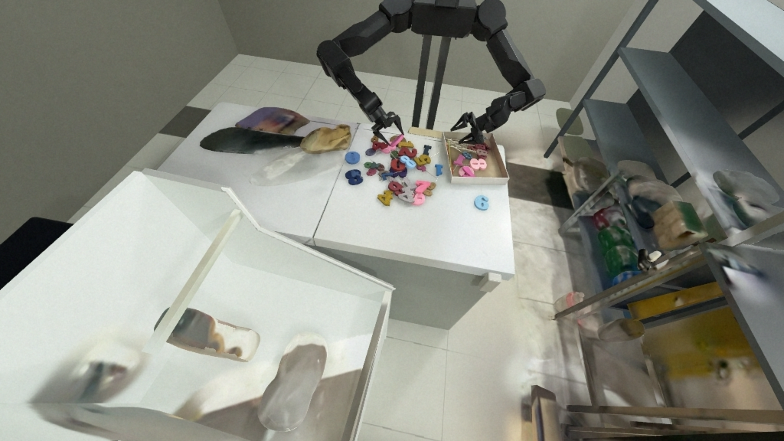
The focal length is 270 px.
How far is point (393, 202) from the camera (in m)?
1.10
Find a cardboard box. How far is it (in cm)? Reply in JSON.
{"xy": [499, 176], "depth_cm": 120.8}
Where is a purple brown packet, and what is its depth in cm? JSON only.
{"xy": [283, 125], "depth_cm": 130.2}
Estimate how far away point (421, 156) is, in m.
1.23
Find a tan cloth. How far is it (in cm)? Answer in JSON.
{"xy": [314, 141], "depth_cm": 120.7}
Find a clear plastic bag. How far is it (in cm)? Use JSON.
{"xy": [318, 161], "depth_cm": 117.8}
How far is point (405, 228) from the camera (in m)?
1.03
